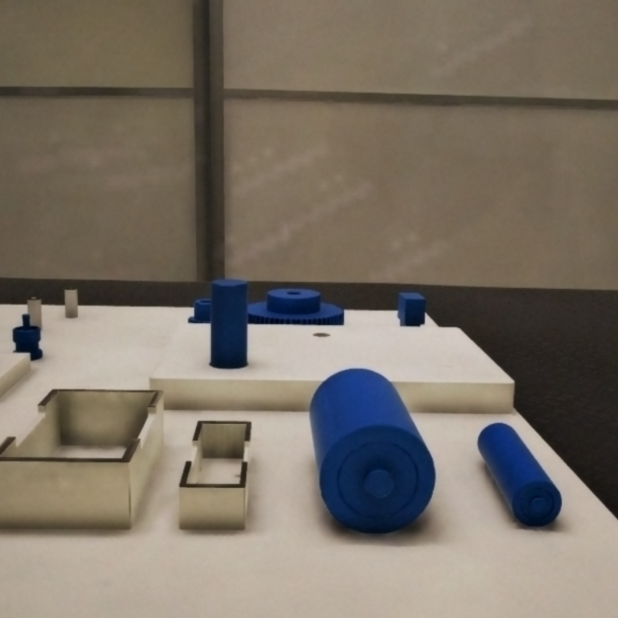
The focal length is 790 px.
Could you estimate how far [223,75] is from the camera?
131.0 cm

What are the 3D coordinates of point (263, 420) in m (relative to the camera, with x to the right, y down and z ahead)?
(-0.018, 0.044, 0.315)

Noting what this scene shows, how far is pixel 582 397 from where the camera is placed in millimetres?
380

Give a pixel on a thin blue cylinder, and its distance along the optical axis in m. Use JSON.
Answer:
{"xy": [524, 480], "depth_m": 0.229}

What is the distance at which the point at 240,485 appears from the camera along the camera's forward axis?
8.73 inches

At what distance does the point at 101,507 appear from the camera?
220 mm

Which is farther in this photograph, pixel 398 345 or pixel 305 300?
pixel 305 300

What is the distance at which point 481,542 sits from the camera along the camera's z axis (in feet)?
0.722

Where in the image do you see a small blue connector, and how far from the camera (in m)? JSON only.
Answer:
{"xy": [27, 338], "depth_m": 0.390}

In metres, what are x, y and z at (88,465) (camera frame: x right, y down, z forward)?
(-0.061, 0.043, 0.218)

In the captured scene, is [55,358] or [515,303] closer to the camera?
[55,358]

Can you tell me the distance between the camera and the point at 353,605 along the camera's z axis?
18.8cm

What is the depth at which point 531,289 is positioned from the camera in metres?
0.690

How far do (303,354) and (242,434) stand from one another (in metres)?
0.097

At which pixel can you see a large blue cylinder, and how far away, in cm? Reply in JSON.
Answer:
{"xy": [354, 424], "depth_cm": 22.1}

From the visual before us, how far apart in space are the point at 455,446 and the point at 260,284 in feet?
1.326

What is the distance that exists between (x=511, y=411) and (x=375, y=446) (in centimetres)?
13.0

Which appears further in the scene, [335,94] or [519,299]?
[335,94]

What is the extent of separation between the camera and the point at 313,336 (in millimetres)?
401

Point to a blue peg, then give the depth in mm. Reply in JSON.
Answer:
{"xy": [223, 346], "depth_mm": 337}

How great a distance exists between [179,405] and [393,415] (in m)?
0.124
